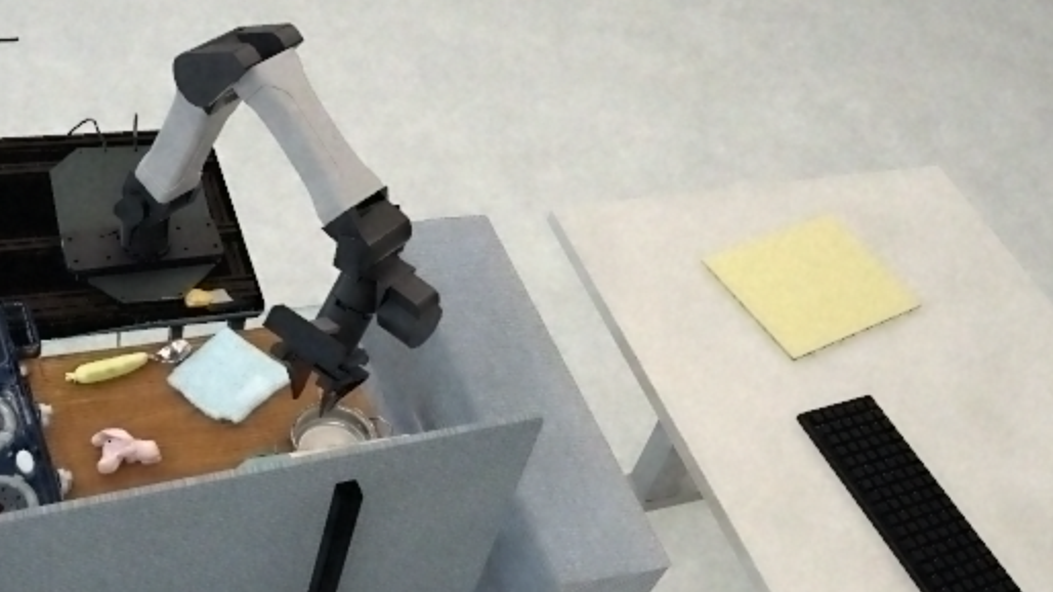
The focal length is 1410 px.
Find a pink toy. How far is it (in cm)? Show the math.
Position in the image: (144, 451)
Opposite edges: (102, 452), (153, 441)
Apparent span = √((153 - 102)² + (452 - 441)²) = 52 px
True span ≈ 5.6 cm
Depth = focal length × true span / apparent span = 1410 × 5.6 / 52 = 151.8 cm
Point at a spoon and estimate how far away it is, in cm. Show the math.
Position in the image: (117, 365)
Opposite edges: (67, 379), (190, 348)
Apparent span = √((190 - 67)² + (379 - 348)²) = 127 px
True span ≈ 15.0 cm
Depth = focal length × true span / apparent span = 1410 × 15.0 / 127 = 166.5 cm
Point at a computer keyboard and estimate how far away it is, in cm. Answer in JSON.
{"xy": [865, 461], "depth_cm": 186.3}
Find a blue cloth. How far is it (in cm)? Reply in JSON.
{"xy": [209, 386], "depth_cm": 169.2}
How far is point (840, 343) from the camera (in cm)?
204.1
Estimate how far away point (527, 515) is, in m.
1.609
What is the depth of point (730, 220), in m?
2.176
